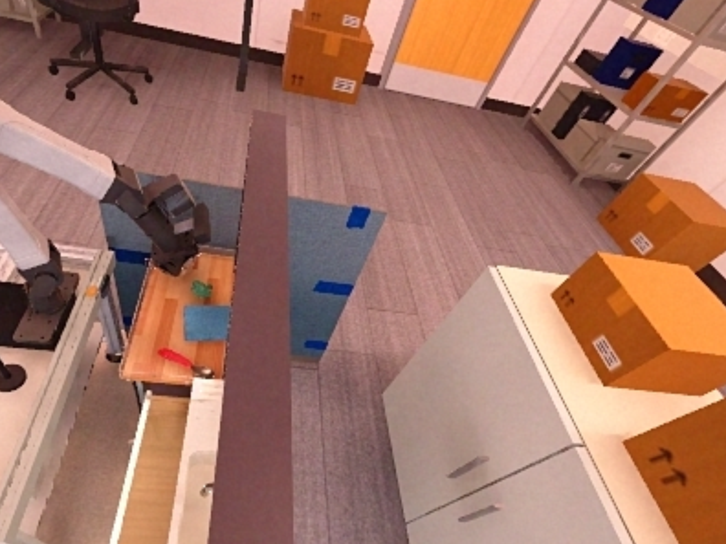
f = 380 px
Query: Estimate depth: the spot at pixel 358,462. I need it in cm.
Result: 122.5 centimeters or so.
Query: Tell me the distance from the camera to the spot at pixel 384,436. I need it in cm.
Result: 133.2 centimeters, roughly.
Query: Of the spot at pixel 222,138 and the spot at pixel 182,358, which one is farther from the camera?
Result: My answer is the spot at pixel 222,138.
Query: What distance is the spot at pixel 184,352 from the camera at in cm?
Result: Maybe 73.5 centimeters.
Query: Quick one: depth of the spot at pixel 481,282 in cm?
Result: The camera is 102.0 centimeters from the spot at pixel 481,282.
